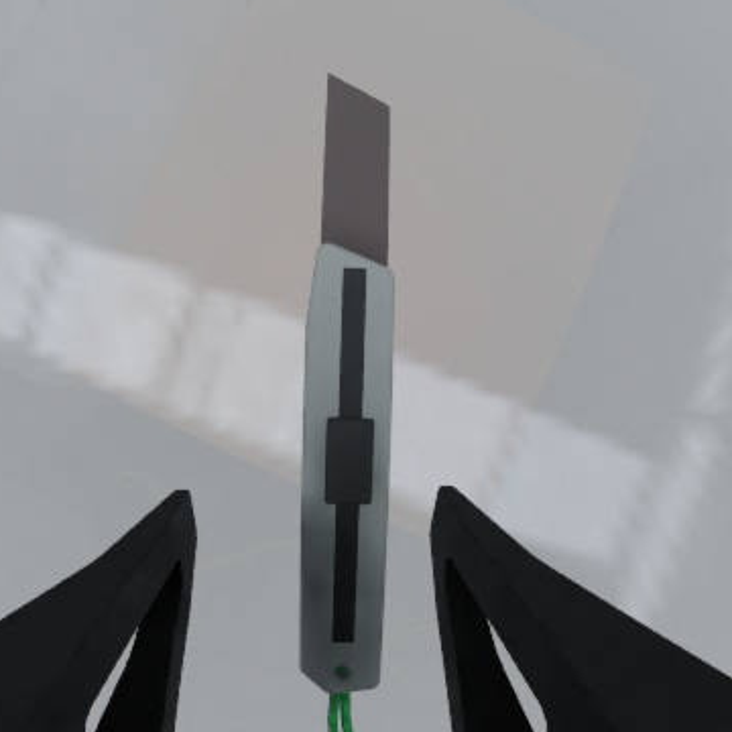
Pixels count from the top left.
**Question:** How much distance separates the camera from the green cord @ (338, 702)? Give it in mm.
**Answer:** 146

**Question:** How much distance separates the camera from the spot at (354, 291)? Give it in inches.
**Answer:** 5.6

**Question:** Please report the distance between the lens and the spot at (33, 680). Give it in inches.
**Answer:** 1.8

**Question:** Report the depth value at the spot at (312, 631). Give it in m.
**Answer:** 0.140

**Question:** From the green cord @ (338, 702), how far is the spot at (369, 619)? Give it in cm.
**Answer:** 3.3

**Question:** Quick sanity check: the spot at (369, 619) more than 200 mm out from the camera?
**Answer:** no

